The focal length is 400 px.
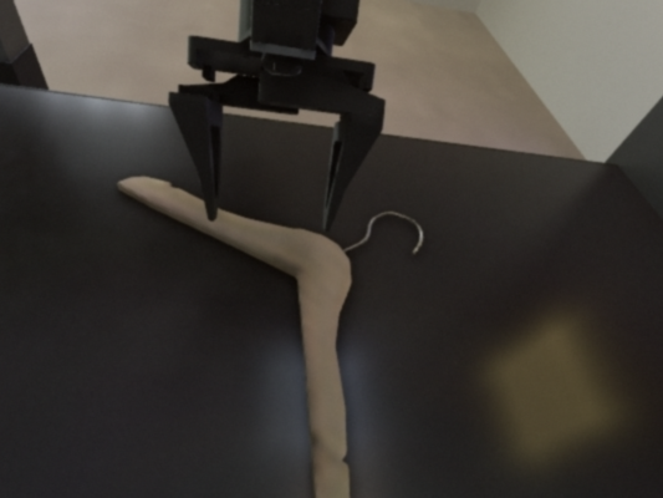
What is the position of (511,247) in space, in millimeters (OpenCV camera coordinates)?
(179, -2, 396)

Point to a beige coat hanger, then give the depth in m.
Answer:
(326, 295), 0.308 m

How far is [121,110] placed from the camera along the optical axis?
16.60 inches

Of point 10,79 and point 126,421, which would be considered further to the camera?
point 10,79

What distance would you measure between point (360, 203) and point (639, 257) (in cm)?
30.2

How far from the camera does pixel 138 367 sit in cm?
25.5

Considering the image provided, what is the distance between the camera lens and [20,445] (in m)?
0.22

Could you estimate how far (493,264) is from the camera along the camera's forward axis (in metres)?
0.38

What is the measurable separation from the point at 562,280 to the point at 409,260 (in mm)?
151

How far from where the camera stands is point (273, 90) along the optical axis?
21.3 cm

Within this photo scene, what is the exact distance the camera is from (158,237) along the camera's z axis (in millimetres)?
324

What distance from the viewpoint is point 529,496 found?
250mm

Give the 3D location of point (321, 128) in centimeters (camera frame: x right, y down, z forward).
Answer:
(-1.2, -14.2, 46.8)

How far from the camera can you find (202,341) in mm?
274

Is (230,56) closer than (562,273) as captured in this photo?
Yes

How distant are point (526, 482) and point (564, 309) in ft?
0.53

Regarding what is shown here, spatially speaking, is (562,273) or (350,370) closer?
(350,370)

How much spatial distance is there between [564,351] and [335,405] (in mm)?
201
